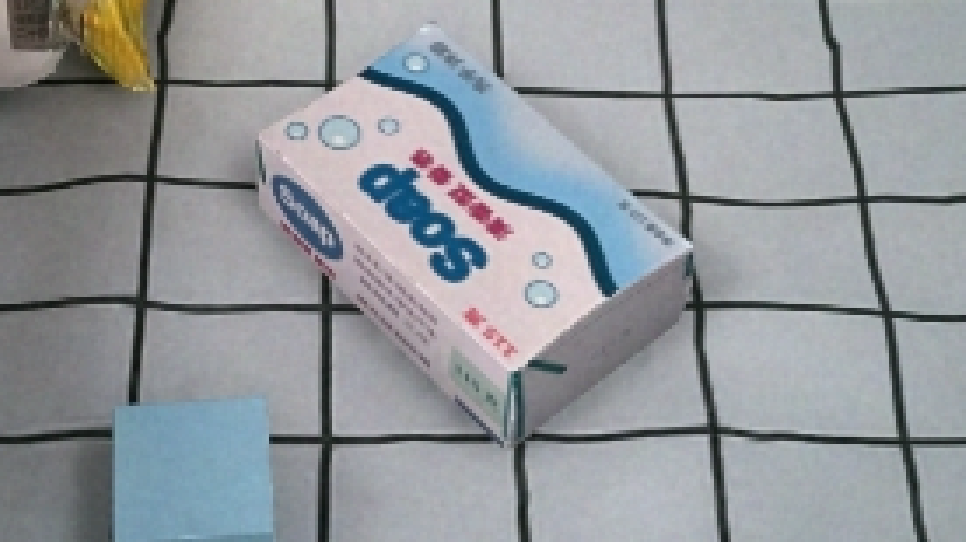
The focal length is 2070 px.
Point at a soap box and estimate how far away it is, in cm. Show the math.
Pixel: (526, 305)
Edge pixels: (336, 87), (615, 367)
Apparent size = √((615 - 336)² + (367 - 87)²) = 395 px
Physical size ≈ 10.1 cm
Distance = focal length · physical size / apparent size = 2070 · 10.1 / 395 = 52.9 cm
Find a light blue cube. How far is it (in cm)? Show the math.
Pixel: (166, 540)
Edge pixels: (112, 508), (272, 499)
Apparent size = √((272 - 112)² + (508 - 499)²) = 160 px
Physical size ≈ 3.5 cm
Distance = focal length · physical size / apparent size = 2070 · 3.5 / 160 = 45.3 cm
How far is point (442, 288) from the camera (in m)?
0.498
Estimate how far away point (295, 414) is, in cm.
51.5
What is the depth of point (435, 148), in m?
0.524
